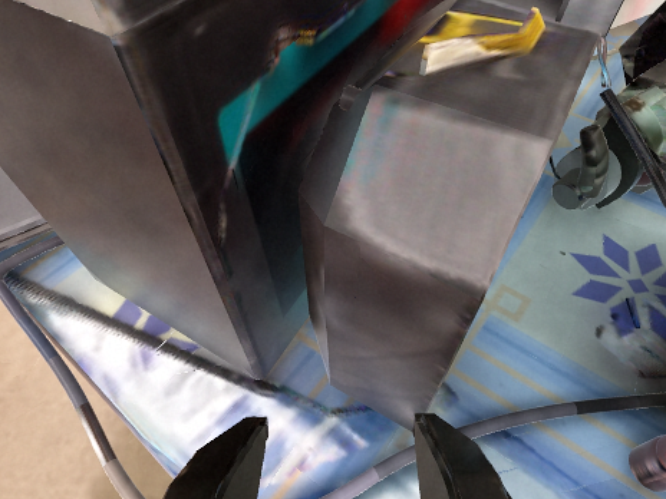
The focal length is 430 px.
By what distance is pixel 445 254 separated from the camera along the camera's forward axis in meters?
0.097

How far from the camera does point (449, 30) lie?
11.7cm

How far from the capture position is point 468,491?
6.1 centimetres

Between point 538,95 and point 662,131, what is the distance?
0.217 meters

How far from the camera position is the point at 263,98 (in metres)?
0.126

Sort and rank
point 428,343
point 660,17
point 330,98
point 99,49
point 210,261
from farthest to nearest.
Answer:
point 660,17, point 330,98, point 210,261, point 428,343, point 99,49

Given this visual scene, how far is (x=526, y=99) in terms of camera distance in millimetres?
95

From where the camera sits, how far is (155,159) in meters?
0.108

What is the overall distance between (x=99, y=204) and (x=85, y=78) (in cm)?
6.9

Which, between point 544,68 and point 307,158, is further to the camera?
point 307,158

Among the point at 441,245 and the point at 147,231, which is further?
the point at 147,231

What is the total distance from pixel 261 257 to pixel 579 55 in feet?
0.397

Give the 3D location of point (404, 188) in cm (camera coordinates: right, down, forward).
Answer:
(1.7, -1.4, 10.0)

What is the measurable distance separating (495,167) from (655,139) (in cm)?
22.7

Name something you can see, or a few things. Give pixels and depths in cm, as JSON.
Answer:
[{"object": "grey cable", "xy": [79, 406], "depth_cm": 23.0}, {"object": "grey box", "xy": [461, 146], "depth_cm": 9.4}]

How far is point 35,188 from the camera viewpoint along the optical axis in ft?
0.633

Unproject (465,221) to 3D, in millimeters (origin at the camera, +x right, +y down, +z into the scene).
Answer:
(30, -6, 94)

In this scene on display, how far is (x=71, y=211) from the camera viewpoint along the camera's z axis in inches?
7.37
